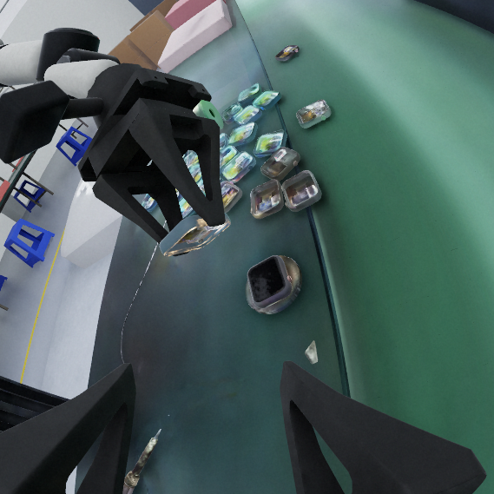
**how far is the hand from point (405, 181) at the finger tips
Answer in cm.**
25.0

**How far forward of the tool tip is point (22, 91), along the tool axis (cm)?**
7.8

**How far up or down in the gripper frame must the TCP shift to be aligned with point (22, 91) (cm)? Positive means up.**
11.6

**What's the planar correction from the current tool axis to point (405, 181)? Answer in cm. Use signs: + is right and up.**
17.9, 5.6

